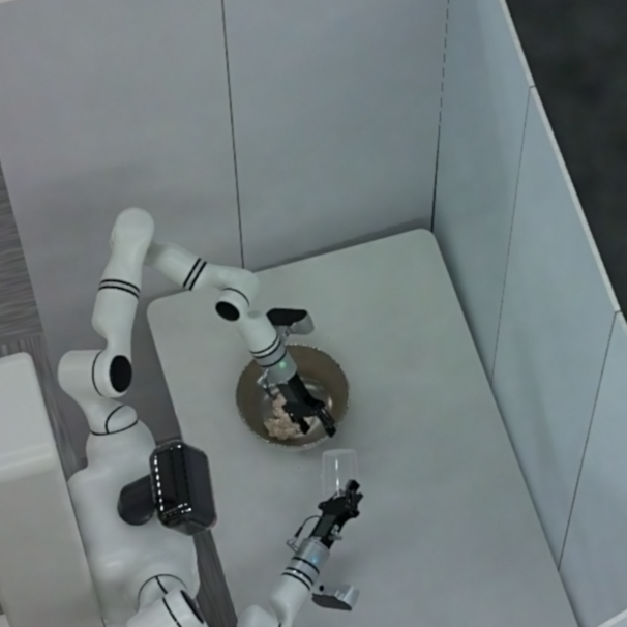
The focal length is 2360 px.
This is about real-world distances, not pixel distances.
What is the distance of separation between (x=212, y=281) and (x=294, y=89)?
1.267 ft

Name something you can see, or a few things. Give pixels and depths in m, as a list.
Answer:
- clear cup (342, 474): 4.273 m

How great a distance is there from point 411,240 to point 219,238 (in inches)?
16.12

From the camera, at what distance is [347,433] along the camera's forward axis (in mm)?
4561

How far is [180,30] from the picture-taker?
3935mm

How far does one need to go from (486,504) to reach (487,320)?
351mm

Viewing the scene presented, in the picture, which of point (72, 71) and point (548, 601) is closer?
point (72, 71)

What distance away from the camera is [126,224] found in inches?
159.54

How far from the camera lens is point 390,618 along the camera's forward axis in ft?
14.400

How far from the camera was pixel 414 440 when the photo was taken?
4552mm

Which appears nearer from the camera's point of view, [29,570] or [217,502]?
[29,570]

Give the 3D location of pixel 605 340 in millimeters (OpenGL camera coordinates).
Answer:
(446, -42, -3591)

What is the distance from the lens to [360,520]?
4.478 m

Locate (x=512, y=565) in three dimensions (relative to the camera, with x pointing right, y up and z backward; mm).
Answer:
(375, -474, -4434)

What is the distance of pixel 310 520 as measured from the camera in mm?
4479

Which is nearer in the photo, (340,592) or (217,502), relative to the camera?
(340,592)

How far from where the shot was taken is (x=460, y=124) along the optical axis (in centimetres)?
431.2

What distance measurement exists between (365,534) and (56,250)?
0.796 m
